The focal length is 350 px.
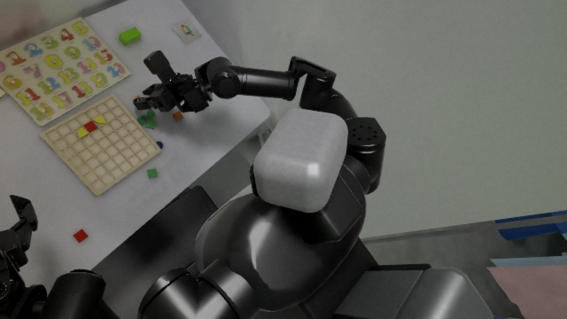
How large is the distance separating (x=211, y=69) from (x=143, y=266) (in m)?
0.901

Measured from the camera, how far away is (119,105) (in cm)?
106.7

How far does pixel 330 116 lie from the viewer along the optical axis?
0.513m

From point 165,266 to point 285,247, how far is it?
1069 mm

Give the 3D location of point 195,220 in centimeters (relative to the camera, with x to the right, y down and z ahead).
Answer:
(-39.1, 26.9, 154.8)

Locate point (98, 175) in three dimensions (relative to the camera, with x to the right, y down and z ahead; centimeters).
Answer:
(-52.2, 4.6, 98.6)

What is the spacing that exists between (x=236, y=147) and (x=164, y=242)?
1.733 feet

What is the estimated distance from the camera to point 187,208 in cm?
154.5

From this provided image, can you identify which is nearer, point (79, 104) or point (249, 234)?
point (249, 234)

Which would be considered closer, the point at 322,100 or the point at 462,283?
the point at 462,283

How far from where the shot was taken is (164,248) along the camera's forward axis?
145.2 cm

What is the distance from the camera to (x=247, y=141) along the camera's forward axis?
1.334 m

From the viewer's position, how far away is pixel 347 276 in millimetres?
622

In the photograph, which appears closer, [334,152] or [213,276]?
[334,152]

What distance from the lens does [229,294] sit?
0.490 metres

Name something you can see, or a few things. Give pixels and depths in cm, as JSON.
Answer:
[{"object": "small picture card", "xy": [185, 26], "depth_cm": 126.9}, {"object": "green rectangular block", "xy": [129, 35], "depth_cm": 112.2}, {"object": "wooden number puzzle board", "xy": [69, 66], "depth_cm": 101.6}, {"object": "wooden grid board", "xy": [104, 146], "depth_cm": 101.6}]

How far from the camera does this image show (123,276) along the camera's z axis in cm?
135.0

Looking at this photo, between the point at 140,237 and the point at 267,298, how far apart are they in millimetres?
1073
